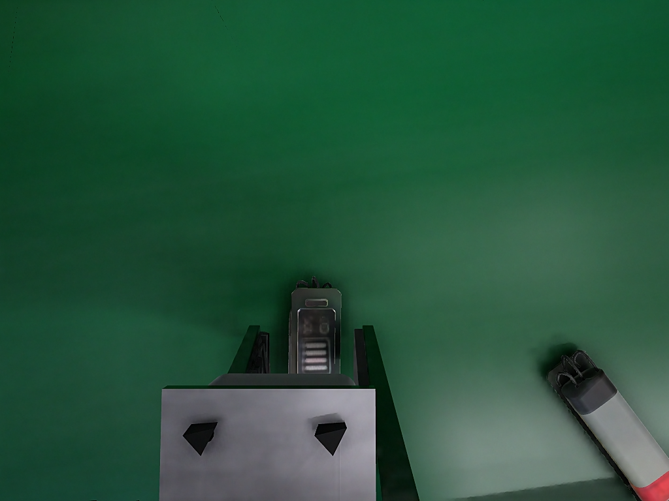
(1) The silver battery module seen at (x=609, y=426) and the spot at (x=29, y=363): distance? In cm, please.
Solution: Approximately 23.0 cm.
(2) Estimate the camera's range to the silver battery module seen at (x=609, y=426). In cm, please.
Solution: Approximately 17.3 cm.
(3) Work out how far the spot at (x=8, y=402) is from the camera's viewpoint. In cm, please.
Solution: Approximately 18.8 cm.
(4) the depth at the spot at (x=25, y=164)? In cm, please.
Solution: Approximately 18.1 cm.
